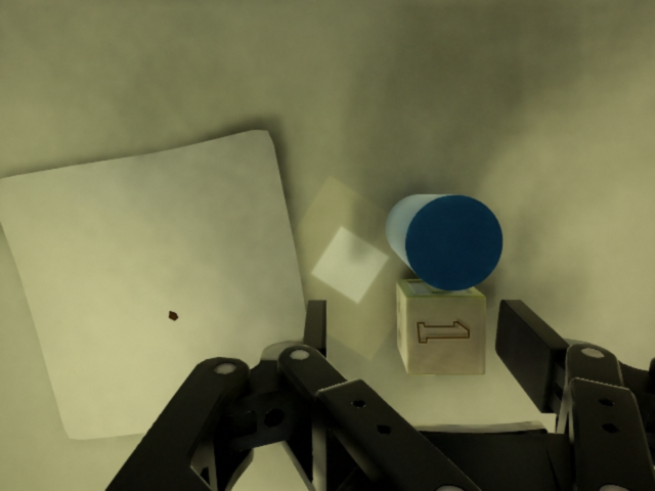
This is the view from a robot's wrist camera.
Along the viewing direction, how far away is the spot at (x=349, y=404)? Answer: 3.6 inches
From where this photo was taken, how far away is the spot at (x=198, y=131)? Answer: 7.4 inches
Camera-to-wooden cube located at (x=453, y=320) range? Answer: 6.5 inches
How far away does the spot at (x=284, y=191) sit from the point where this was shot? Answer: 7.5 inches
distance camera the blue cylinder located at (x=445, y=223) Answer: 5.2 inches
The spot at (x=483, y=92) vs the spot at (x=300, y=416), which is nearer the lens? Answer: The spot at (x=300, y=416)
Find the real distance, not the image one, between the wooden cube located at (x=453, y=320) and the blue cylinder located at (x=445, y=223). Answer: 1.9 inches
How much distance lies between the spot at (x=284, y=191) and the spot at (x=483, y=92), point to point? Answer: 3.6 inches
